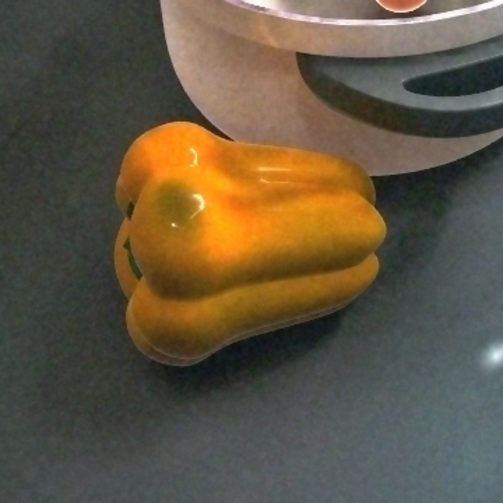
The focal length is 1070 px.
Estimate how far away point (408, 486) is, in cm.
21.8
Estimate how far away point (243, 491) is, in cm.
22.0
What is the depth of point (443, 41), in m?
0.228
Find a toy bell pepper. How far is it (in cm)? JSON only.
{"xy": [224, 225], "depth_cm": 21.1}
